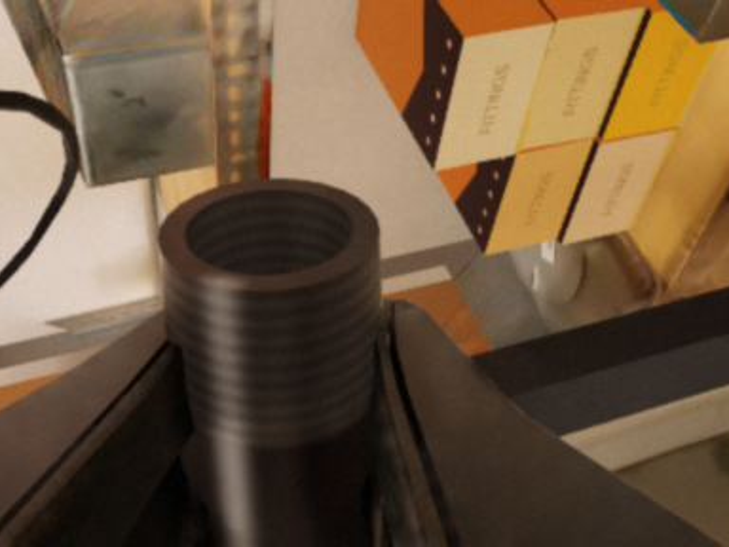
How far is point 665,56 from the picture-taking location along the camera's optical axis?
82.4 cm

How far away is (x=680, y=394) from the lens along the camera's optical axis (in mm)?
564

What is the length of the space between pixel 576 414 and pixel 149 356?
0.488 meters

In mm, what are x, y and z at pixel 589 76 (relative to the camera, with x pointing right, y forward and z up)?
(200, 823, 175)

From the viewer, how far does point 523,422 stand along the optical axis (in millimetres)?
63

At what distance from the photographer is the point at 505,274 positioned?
4.178 feet

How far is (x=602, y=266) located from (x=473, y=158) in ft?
0.919

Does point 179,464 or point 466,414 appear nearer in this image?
point 466,414

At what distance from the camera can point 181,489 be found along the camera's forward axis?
0.292 ft

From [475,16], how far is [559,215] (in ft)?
0.948

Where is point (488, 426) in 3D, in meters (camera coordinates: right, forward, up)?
(0.008, 0.062, -0.010)

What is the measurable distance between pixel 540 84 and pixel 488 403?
775 mm

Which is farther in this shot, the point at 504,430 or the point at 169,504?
the point at 169,504

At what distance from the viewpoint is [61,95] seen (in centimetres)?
65.6

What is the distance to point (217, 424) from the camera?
81 millimetres

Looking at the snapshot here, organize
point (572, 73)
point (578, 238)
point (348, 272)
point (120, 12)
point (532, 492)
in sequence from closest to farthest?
point (532, 492), point (348, 272), point (120, 12), point (572, 73), point (578, 238)

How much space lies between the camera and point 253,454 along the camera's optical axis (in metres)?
0.081
